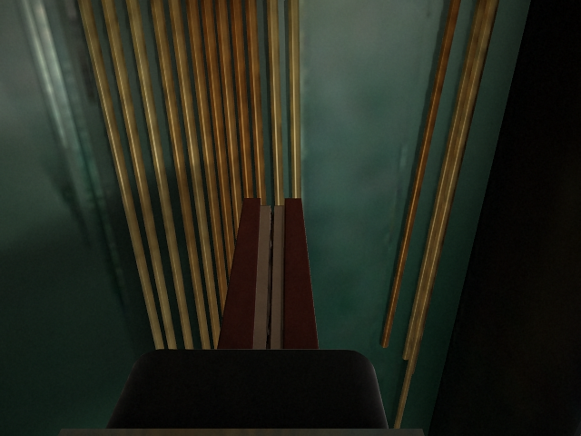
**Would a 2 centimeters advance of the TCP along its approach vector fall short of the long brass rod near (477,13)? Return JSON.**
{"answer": true}

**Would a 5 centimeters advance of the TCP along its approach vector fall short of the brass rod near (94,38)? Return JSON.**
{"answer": false}

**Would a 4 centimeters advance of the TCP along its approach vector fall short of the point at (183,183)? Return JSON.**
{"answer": false}

